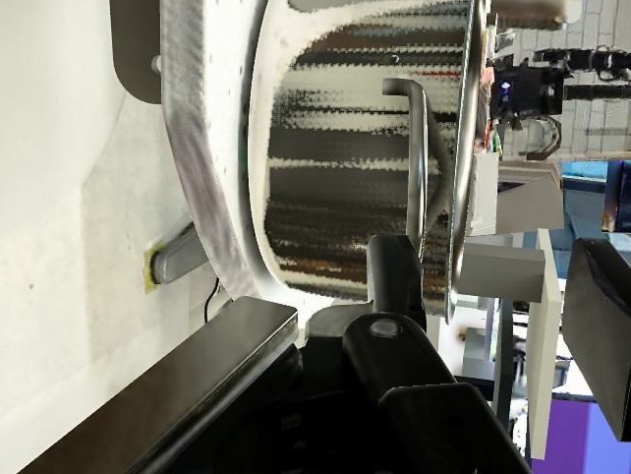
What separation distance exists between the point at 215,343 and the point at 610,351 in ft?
0.229

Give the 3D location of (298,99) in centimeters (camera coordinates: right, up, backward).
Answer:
(-0.5, 3.7, -23.3)

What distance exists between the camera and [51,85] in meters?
1.236

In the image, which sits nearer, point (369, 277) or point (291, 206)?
point (369, 277)

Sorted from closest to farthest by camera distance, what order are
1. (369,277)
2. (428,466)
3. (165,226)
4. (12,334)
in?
(428,466)
(369,277)
(12,334)
(165,226)

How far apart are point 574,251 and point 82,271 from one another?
1298 millimetres

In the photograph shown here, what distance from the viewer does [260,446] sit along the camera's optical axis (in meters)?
0.118

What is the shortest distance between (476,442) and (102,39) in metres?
1.379

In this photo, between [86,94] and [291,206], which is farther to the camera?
[86,94]

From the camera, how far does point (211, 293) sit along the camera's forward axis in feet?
6.759

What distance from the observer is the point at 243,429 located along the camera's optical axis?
4.46 inches

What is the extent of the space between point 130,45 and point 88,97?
0.835 metres

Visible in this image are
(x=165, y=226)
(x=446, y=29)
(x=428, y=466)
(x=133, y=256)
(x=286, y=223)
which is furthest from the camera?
(x=165, y=226)

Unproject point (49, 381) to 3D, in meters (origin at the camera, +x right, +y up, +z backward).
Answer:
(-0.410, -0.222, -1.318)

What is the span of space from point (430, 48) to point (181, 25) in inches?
2.58

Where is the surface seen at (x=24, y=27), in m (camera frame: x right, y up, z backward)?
(-0.395, 0.284, -1.149)

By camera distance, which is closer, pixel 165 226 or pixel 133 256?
pixel 133 256

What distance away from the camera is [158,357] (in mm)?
1763

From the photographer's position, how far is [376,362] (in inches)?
4.53

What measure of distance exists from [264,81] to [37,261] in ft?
3.565

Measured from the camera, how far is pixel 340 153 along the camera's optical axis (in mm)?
232

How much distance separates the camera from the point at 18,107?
45.48 inches

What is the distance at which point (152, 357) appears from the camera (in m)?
1.731
